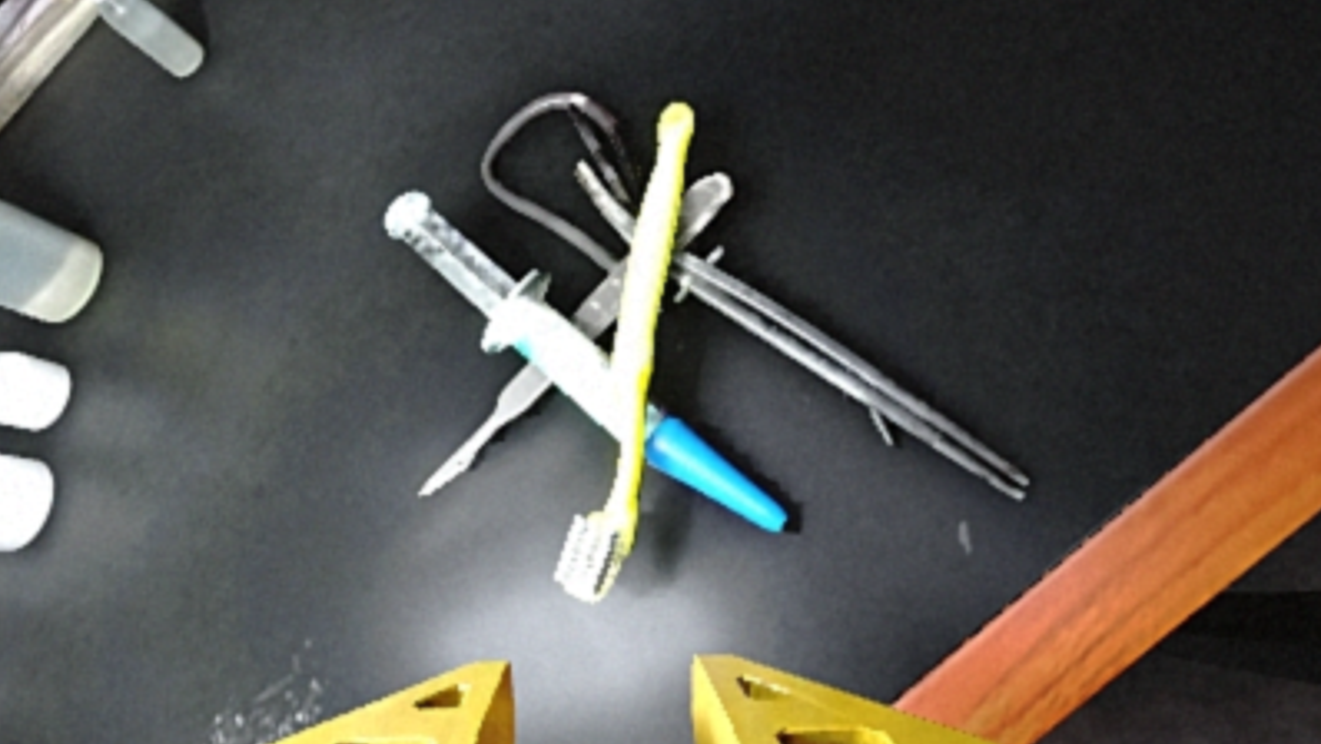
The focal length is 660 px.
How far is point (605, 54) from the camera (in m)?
0.249
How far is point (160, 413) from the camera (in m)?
0.281
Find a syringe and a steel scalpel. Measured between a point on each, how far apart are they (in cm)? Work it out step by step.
Syringe: at (555, 333), depth ≈ 19.6 cm
Steel scalpel: at (532, 390), depth ≈ 21.2 cm
Gap across the image ≈ 1.9 cm
Depth gap = 21.2 - 19.6 = 1.6 cm
Distance = sqrt(gap across the image^2 + depth gap^2) = sqrt(1.9^2 + 1.6^2) = 2.5 cm
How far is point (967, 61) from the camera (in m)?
0.198
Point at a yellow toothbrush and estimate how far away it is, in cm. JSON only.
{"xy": [605, 543], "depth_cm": 16.1}
